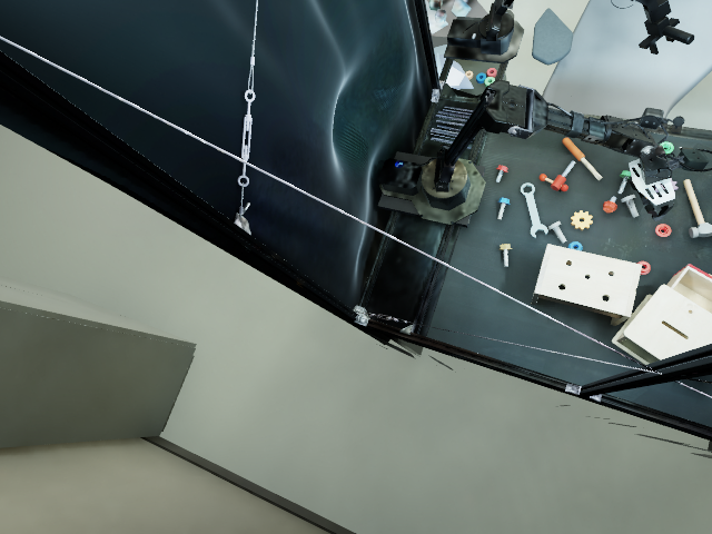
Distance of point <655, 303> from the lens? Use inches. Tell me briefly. Depth: 40.6 inches.
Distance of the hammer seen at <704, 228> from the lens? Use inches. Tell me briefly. Depth: 44.1 inches.
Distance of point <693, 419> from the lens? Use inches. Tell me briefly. Depth: 41.0 inches.
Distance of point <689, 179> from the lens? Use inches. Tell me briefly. Depth: 46.3 inches.
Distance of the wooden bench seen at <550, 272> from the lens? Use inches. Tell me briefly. Depth: 43.2 inches.
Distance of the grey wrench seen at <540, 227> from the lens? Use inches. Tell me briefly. Depth: 49.2 inches.
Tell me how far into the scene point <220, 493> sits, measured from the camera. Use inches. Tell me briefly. 72.2 inches.
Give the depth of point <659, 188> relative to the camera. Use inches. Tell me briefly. Around 40.6 inches.
